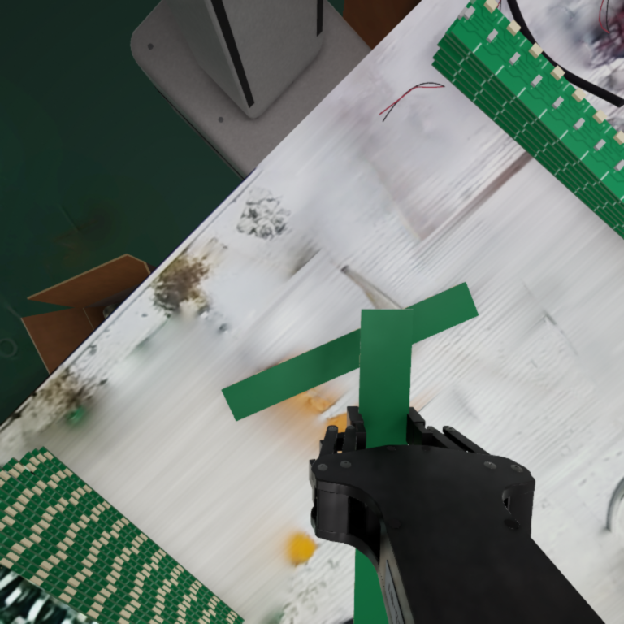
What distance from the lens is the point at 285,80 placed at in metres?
0.623

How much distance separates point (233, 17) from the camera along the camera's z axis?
0.418m

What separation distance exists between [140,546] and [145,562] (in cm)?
1.3

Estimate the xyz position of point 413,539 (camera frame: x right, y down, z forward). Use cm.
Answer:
(3.0, 6.7, 8.6)

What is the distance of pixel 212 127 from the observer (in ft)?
2.156

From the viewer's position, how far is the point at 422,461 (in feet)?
0.406

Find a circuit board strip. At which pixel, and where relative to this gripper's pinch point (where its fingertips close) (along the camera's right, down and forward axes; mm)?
[382,383], offset (-1, -27, -10)

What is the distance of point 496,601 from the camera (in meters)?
0.069

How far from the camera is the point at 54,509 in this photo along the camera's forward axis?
0.758ft

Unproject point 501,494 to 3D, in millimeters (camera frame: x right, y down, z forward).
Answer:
(68, 65, 105)

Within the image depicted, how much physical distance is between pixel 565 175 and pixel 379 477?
0.276 m

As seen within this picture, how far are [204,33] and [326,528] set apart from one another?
64.9 centimetres

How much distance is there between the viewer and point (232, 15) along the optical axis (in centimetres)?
41.5

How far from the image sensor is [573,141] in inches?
8.34

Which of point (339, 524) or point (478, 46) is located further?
point (478, 46)

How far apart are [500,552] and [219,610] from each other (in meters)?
0.304

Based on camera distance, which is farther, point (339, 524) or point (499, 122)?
point (499, 122)

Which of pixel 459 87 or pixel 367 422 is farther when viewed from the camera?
pixel 459 87
